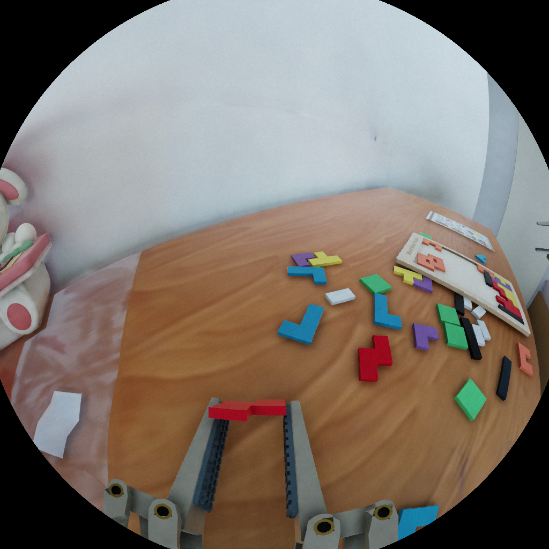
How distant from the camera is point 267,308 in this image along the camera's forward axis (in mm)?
199

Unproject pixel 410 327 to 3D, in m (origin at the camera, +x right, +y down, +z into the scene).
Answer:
(0.139, 0.054, 0.168)

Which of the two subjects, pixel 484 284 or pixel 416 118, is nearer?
pixel 484 284

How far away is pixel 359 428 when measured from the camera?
0.327 feet

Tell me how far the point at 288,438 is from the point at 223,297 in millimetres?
164

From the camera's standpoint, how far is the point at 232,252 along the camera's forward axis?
292mm

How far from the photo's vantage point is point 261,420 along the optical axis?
0.109 meters

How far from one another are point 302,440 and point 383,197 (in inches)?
32.39

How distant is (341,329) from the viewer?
0.571 ft

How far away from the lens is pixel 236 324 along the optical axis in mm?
180

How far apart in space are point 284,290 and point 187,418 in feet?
0.518

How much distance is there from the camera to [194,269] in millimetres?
254

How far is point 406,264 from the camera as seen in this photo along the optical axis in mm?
249

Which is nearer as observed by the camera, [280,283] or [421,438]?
[421,438]

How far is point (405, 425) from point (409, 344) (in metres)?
0.080

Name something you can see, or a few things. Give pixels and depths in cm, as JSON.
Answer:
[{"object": "green square block", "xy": [463, 398], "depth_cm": 9.1}, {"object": "red zigzag block", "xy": [266, 406], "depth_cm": 7.5}, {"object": "light wooden puzzle tray", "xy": [460, 274], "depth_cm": 23.4}, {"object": "picture instruction sheet", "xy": [437, 217], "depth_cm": 51.0}]

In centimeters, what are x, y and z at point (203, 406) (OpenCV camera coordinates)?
(-5.0, 9.2, 11.5)

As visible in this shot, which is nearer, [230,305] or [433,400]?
[433,400]
